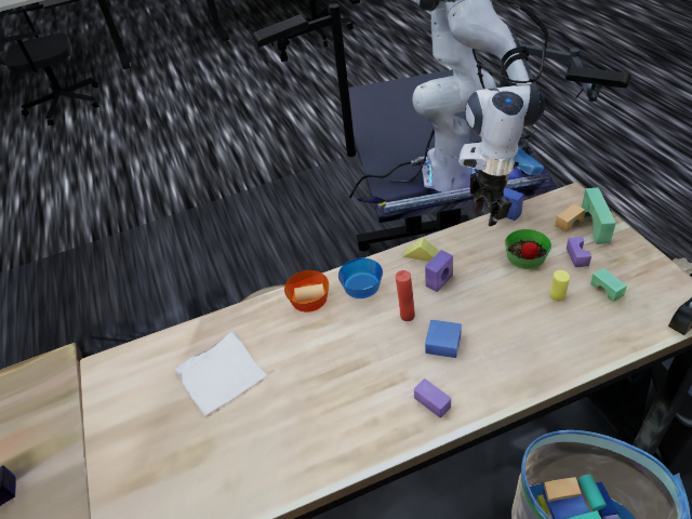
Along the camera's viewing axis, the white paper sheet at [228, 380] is 1.4 m out.
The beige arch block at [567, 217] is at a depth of 1.6 m.
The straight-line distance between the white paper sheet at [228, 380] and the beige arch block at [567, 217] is 1.0 m.
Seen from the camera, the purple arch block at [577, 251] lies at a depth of 1.5 m.
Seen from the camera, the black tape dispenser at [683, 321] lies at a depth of 1.3 m.
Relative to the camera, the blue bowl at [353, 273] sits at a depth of 1.6 m.
